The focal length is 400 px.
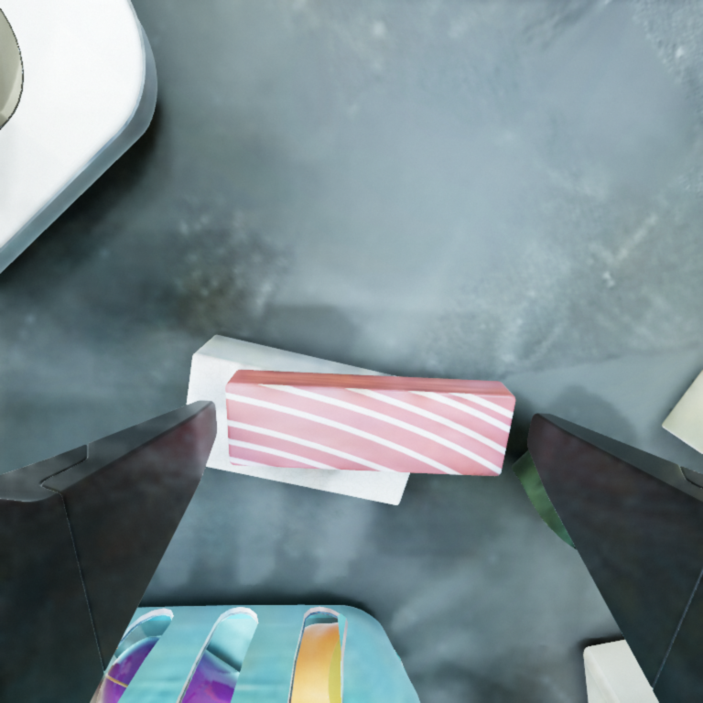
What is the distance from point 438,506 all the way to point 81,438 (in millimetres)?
134

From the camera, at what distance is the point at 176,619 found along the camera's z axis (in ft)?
0.495

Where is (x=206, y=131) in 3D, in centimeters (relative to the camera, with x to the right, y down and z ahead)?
(-4.1, -6.2, 11.1)

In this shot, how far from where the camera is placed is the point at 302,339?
131 mm

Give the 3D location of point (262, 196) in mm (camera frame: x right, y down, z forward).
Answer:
(-26, -46, 117)

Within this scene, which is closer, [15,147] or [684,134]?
[15,147]

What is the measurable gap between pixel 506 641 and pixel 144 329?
0.198m

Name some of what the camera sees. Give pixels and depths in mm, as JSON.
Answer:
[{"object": "toy salmon", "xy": [439, 440], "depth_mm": 107}]

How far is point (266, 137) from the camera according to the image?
11.2 centimetres

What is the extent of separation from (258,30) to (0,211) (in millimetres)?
76

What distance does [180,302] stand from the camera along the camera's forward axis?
12.7 centimetres

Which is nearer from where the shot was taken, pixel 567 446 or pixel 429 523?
pixel 567 446

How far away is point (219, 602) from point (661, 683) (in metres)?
0.156

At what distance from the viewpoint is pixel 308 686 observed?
0.139 meters

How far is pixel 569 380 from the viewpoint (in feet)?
0.446

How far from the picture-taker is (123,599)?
2.84 inches

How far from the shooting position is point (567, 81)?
0.108 m

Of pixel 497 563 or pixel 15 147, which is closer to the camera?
pixel 15 147
